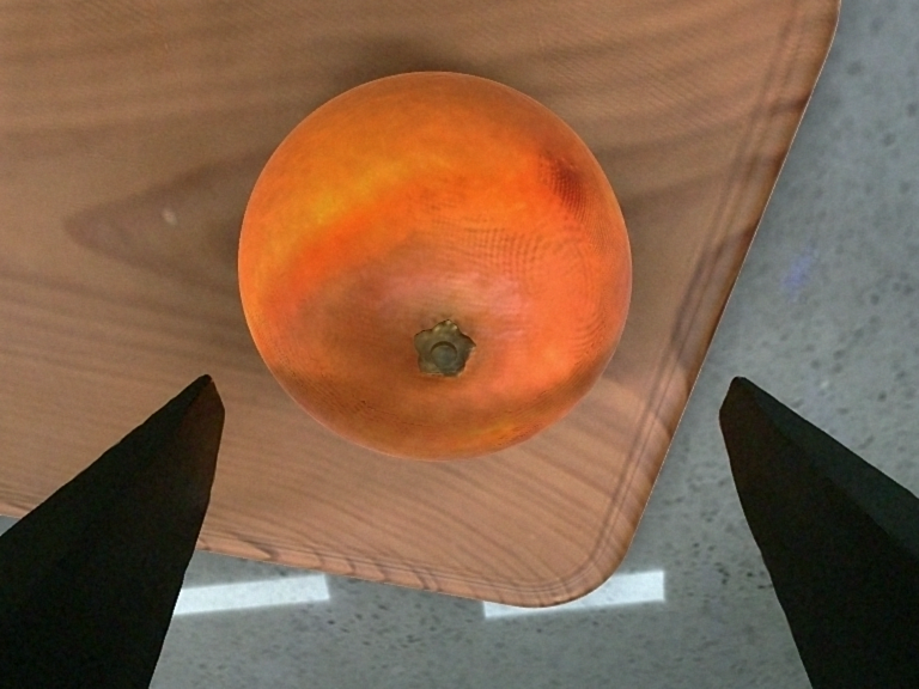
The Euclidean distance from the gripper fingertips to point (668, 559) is 6 in.
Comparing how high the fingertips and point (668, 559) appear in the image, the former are higher.
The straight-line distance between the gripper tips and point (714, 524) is 6 in.
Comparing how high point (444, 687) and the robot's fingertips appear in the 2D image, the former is lower.
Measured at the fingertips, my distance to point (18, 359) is 6 in.
